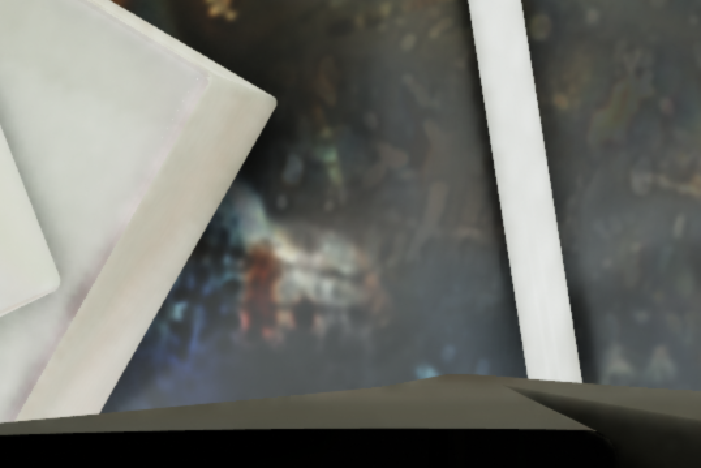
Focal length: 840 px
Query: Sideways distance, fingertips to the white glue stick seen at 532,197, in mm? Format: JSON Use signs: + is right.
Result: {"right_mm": 21}
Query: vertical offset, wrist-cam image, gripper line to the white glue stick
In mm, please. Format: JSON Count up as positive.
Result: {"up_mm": 5}
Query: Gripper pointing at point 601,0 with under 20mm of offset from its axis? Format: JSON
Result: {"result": false}
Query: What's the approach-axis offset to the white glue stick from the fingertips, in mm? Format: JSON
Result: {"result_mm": 91}
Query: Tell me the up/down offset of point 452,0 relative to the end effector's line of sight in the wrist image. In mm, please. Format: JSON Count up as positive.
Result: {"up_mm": 43}
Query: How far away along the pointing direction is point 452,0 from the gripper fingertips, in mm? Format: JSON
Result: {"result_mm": 107}
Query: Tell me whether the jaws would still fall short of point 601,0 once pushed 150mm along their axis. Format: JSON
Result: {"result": false}
